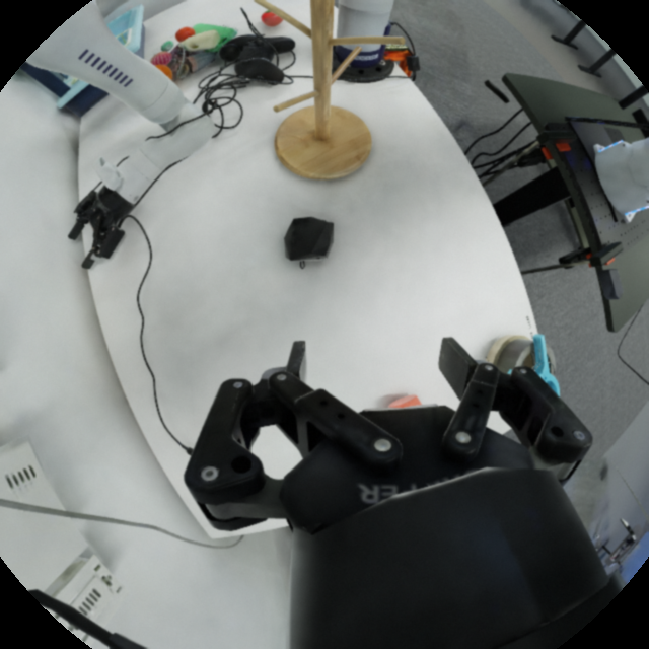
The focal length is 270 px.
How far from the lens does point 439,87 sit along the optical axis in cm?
110.0

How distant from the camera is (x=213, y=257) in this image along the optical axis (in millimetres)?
405

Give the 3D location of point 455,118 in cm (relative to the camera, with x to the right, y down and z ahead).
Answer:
(73.4, -115.4, 110.9)

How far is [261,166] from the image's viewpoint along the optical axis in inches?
15.73

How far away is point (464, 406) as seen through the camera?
8.4 cm

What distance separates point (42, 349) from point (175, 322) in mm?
242

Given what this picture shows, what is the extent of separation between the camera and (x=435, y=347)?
1.348 feet

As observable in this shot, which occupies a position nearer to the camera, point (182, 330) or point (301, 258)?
point (301, 258)

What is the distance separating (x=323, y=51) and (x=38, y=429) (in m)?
0.584

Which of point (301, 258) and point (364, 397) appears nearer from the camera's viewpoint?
point (301, 258)

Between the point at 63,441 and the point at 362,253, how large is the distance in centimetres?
53.9

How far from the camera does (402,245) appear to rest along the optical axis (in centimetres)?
40.5

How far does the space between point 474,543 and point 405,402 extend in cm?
36.9

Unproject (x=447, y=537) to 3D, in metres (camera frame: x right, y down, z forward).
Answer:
(0.018, 0.032, 0.029)

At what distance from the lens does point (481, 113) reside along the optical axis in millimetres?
1106

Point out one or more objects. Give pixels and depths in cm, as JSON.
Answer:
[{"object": "wooden mug tree", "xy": [323, 155], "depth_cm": 38.6}, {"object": "black faceted block", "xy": [316, 235], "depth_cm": 35.3}, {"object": "cream tape roll", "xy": [499, 346], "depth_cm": 39.0}]

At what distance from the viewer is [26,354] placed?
0.227 m
